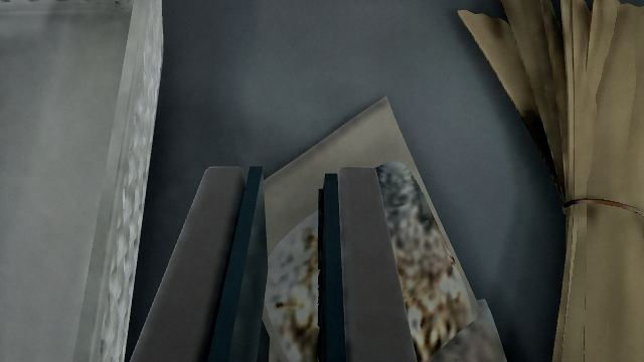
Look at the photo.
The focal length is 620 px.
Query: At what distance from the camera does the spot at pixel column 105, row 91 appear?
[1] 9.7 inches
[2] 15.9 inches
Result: 1
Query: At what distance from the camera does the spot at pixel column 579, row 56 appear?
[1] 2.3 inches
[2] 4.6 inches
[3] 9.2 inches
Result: 3
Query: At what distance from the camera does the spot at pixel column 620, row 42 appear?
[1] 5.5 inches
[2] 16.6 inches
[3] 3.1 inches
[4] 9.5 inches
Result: 4
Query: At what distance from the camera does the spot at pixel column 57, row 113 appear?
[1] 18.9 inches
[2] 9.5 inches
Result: 2
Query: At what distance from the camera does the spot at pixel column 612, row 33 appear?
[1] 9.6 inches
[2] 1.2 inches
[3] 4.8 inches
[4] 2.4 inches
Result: 1
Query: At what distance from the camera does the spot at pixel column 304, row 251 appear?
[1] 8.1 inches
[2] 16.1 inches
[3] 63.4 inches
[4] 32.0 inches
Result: 1
